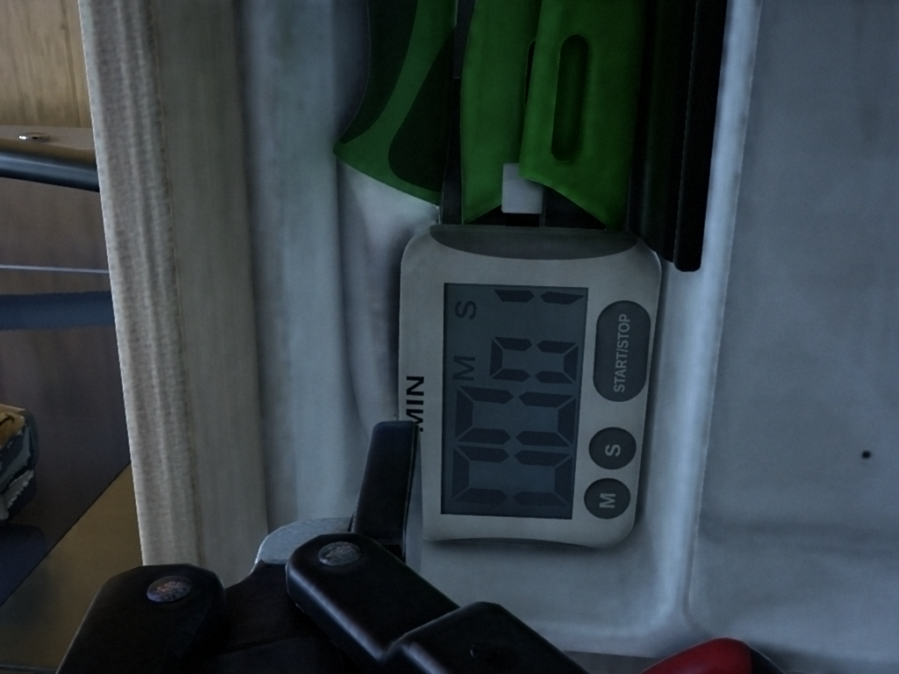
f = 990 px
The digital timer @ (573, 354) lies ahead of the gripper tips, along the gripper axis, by 2.7 inches.
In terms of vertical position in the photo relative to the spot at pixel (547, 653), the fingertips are further up.
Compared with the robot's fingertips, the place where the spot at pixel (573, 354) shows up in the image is higher.
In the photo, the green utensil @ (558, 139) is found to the left of the gripper.
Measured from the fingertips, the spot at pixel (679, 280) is 2.6 inches away.
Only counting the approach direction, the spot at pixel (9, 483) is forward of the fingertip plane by 3.6 inches.
